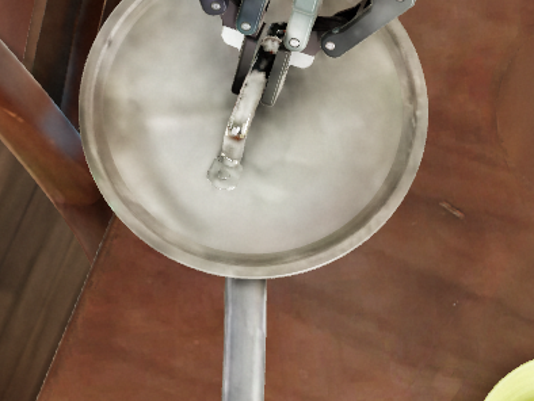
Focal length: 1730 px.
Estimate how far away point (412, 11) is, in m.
1.067
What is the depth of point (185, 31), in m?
0.965
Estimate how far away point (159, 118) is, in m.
0.948
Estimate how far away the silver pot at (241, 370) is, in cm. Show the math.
Real span ~ 2.2 cm
Edge pixels: (221, 398), (264, 400)
Span in pixels = sqrt((264 - 221)**2 + (400 - 398)**2) = 43 px
Depth = focal length * real span / span in pixels = 1730 * 2.2 / 43 = 88.5 cm
